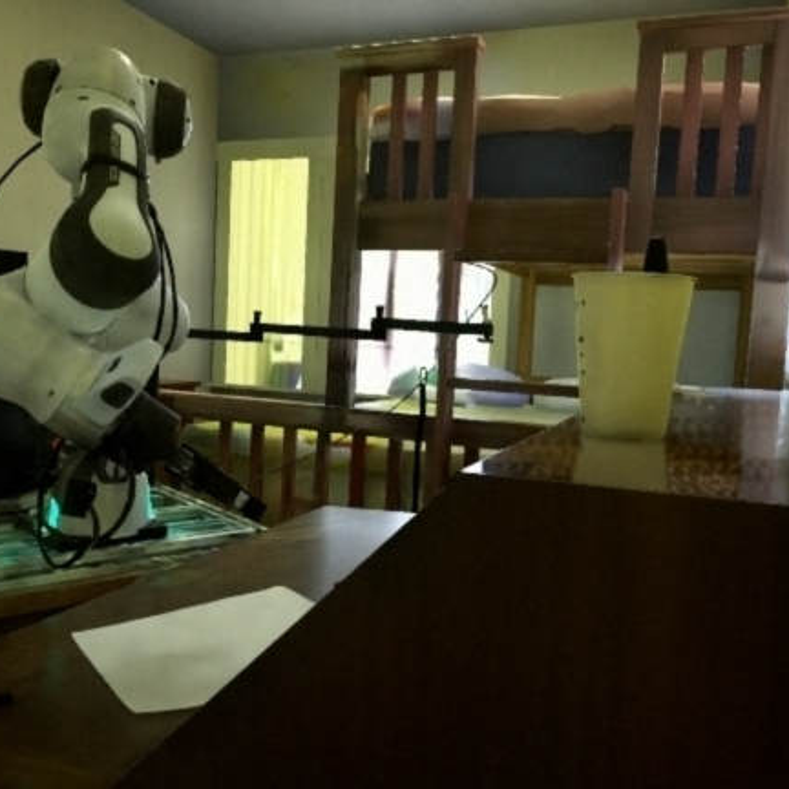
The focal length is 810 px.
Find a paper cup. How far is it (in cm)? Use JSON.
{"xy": [623, 377], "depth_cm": 54.9}
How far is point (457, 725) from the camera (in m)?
0.403
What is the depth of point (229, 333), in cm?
181.8
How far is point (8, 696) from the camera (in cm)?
69.3
